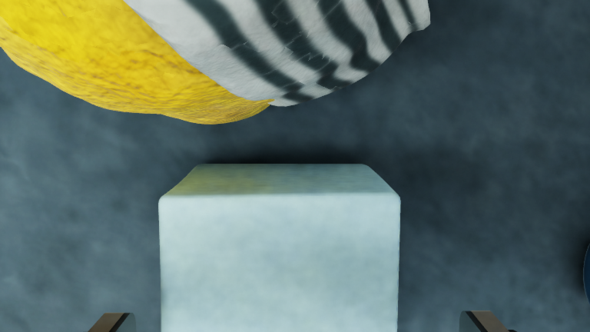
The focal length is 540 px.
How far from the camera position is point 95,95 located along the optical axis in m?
0.137

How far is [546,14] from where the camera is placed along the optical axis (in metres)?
0.215

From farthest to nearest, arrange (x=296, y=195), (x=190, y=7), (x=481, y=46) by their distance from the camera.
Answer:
(x=481, y=46) > (x=296, y=195) > (x=190, y=7)

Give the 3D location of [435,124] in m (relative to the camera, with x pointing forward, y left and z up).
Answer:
(0.220, -0.057, 0.017)

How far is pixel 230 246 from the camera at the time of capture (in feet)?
0.505

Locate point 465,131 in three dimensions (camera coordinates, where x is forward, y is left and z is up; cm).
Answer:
(22.0, -7.0, 1.4)

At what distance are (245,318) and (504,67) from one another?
0.469ft

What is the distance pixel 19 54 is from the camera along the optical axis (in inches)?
4.95

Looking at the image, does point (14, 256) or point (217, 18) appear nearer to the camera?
point (217, 18)

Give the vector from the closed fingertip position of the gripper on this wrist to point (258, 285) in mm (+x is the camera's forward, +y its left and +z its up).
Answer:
(7, 11, 13)

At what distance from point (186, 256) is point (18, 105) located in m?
0.114

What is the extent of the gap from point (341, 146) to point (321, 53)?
10.2 centimetres

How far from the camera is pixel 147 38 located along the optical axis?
113mm

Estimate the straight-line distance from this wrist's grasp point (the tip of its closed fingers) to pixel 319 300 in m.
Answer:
0.012

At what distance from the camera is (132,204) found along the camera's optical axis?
22.3 centimetres

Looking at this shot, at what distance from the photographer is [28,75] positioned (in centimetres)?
21.6

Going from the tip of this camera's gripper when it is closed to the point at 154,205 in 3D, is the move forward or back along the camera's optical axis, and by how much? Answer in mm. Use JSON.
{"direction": "forward", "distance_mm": 75}

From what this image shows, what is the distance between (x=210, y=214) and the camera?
153 millimetres

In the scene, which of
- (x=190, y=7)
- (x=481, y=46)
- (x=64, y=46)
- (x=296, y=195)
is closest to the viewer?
(x=190, y=7)

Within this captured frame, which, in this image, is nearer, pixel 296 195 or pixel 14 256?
pixel 296 195

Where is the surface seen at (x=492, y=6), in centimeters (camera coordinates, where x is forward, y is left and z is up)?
(21.4, -7.8, 6.3)

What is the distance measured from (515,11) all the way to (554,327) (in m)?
0.134

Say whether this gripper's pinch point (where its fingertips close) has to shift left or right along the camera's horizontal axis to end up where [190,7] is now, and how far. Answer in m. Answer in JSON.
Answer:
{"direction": "left", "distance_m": 0.019}

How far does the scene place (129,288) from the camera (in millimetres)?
228

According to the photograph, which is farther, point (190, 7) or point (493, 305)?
point (493, 305)

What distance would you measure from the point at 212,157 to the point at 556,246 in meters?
0.149

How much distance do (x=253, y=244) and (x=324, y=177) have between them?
41mm
